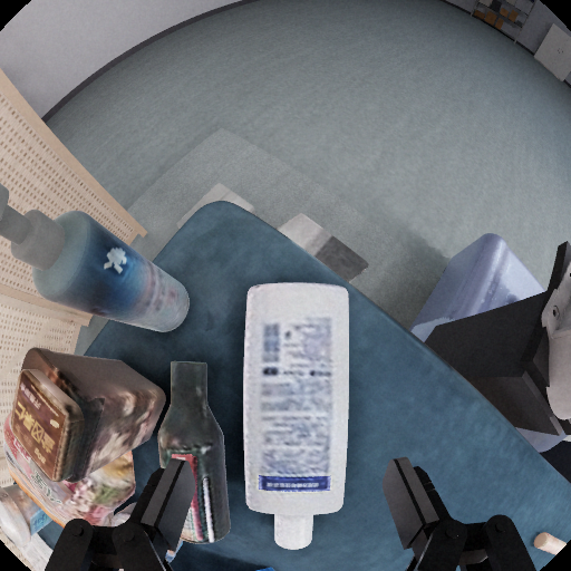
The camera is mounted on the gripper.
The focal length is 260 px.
> Give me the depth of point (552, 363). Use mm.
168mm.
> At what distance from the camera does the blue pump bottle near (103, 271) appear? Use mm.
103mm.
> Let me know the depth of the white bottle near (300, 327). Use mm.
175mm.
